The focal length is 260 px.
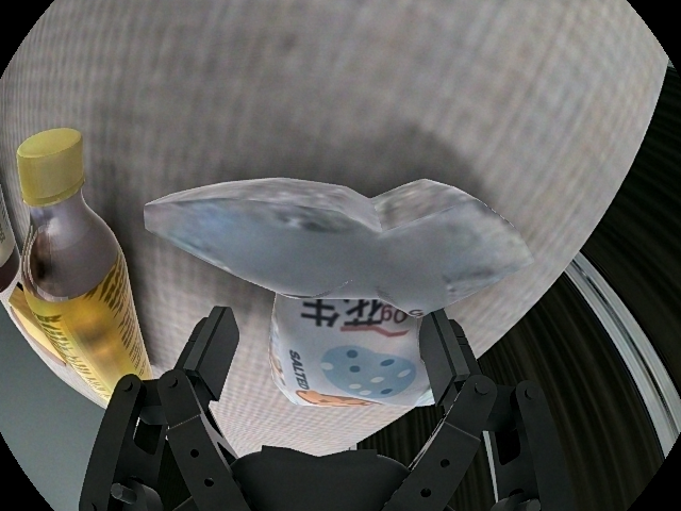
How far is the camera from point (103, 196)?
88 millimetres

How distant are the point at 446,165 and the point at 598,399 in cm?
59.0

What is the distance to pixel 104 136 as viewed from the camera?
0.237ft

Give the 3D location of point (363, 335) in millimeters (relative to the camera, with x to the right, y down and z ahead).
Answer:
(9, 32, 102)

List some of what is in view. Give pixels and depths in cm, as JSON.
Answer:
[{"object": "white snack bag", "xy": [331, 292], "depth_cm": 8.6}, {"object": "bottle", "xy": [70, 305], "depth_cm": 6.2}]

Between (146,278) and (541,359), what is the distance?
0.76m

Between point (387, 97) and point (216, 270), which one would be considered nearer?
point (387, 97)

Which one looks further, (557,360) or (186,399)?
(557,360)

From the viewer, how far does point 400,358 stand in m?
0.12

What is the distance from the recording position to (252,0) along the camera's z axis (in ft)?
0.17

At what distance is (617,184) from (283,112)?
15.4 cm

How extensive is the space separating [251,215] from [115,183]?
0.09 meters

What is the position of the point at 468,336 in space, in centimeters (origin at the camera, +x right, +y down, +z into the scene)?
(7.4, 4.7, 13.5)

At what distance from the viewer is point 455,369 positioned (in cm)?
7.7

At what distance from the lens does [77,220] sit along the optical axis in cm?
6.3

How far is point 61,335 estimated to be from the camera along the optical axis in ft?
0.21

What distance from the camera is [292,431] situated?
0.809 ft

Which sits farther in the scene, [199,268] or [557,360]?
[557,360]
